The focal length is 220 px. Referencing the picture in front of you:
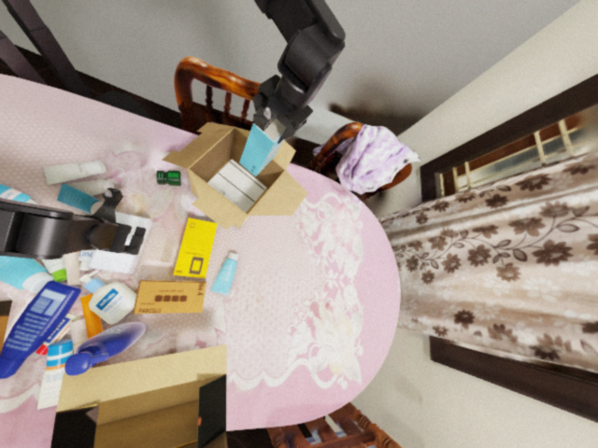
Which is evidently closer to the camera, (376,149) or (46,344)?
(46,344)

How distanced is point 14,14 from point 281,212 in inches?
34.40

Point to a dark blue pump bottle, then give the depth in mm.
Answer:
(127,334), 481 mm

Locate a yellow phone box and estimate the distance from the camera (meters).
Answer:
(193, 248), 0.644 meters

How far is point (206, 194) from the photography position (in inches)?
21.64

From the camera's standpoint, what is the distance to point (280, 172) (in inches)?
27.45

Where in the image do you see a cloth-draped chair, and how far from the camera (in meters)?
(357, 169), 0.840 meters

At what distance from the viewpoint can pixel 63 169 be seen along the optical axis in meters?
0.597

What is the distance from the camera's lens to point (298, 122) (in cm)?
41.8

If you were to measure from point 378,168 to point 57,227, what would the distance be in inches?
34.34

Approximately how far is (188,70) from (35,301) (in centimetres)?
70.8

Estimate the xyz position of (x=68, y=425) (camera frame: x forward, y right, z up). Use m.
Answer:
(0.392, -0.420, -0.367)

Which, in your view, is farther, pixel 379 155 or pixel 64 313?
pixel 379 155

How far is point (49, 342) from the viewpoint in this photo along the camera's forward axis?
1.692ft

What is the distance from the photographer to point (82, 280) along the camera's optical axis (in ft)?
1.829

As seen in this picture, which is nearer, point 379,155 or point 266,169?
point 266,169

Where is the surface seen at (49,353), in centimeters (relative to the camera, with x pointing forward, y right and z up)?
(49.9, -57.9, -30.0)

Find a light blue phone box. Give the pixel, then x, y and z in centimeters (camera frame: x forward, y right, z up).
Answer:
(262, 156), at (52.9, -9.1, 16.6)

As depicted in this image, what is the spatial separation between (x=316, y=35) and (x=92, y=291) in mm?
765

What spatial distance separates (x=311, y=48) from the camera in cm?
33.2

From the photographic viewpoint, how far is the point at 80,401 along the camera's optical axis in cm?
40.8
